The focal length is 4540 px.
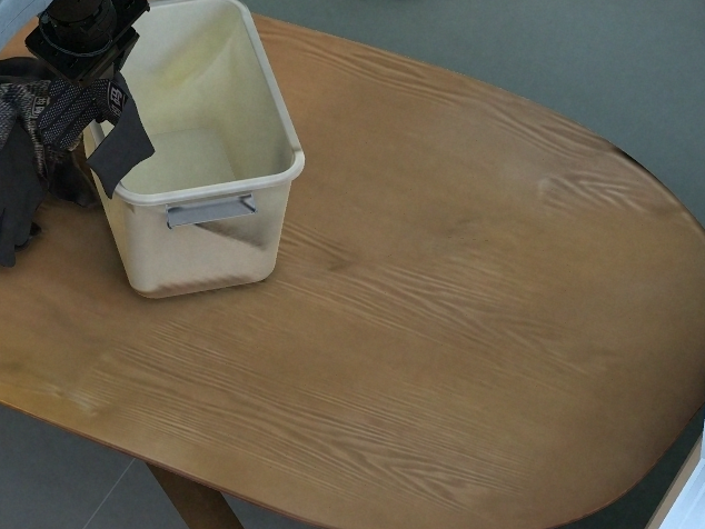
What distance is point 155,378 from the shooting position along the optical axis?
424.4 cm

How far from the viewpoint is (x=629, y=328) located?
4311 mm

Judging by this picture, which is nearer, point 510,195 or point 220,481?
point 220,481

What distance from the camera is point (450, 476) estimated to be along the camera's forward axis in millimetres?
4164

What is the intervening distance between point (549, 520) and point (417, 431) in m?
0.161

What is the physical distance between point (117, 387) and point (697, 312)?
1.839ft

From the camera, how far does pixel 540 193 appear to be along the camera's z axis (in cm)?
444.4

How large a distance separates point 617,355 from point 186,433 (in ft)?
1.378

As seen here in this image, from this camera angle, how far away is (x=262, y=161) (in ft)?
14.292

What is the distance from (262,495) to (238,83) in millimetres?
477

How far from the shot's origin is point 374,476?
4161 mm

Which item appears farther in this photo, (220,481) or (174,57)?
(174,57)

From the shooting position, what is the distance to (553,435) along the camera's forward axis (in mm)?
4206

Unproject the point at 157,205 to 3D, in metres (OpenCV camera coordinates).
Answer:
(-0.181, -0.055, 4.217)

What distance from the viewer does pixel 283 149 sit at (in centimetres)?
428.5

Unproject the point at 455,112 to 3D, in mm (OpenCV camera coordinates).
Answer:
(103, -151, 4527)

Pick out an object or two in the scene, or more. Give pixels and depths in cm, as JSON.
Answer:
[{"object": "black knit glove", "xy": [115, 158], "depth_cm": 417.7}]
